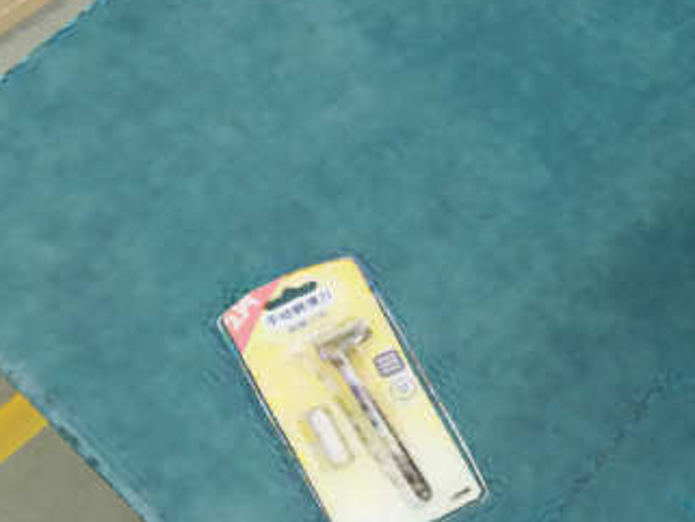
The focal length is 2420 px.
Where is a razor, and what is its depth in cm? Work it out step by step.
Location: (323, 323)
Endpoints: (284, 443), (421, 366)
Size in the image = √((421 − 284)² + (443 − 366)²) = 157 px
True size ≈ 10.3 cm
Distance = focal length × true size / size in the image = 2420 × 10.3 / 157 = 158.8 cm
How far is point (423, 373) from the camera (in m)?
1.575
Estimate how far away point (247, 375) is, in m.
1.578
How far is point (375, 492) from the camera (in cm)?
154.7
